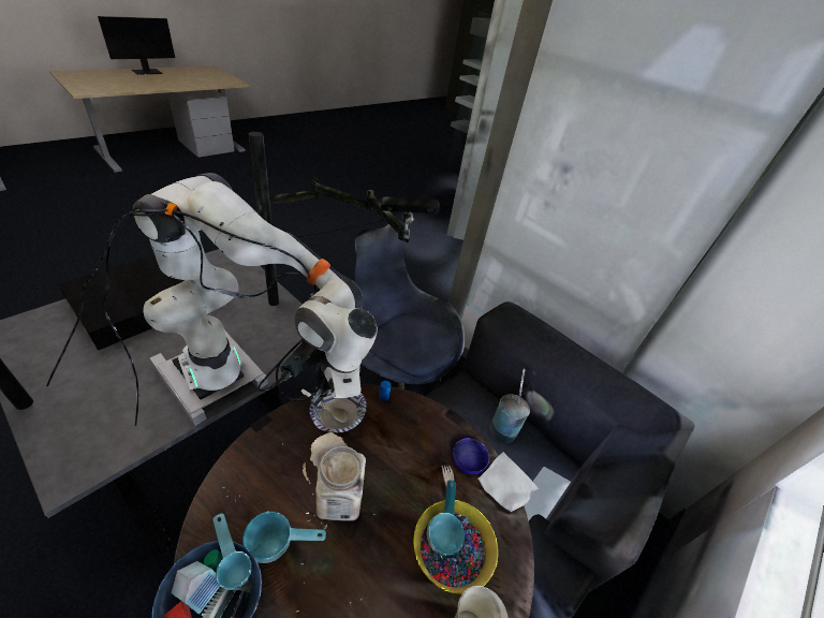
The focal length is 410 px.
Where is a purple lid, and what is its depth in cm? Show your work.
Location: (467, 461)
Opposite edges: (452, 455), (488, 455)
Size in pixels = 488 - 452 = 36 px
Real size: about 9.7 cm
Distance from the camera = focal length * real size / size in pixels = 410 * 9.7 / 36 = 110.5 cm
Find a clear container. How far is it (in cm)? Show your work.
Location: (341, 474)
Opposite edges: (336, 520), (343, 446)
Size in pixels = sqrt((343 - 336)^2 + (520 - 446)^2) = 74 px
Real size: about 16.6 cm
Distance from the camera = focal length * real size / size in pixels = 410 * 16.6 / 74 = 92.0 cm
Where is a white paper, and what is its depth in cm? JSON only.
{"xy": [497, 479], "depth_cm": 102.5}
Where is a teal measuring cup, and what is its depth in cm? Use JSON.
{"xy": [259, 540], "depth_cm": 85.5}
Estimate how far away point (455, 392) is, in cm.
211.4
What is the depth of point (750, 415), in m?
1.661
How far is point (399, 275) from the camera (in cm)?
255.4
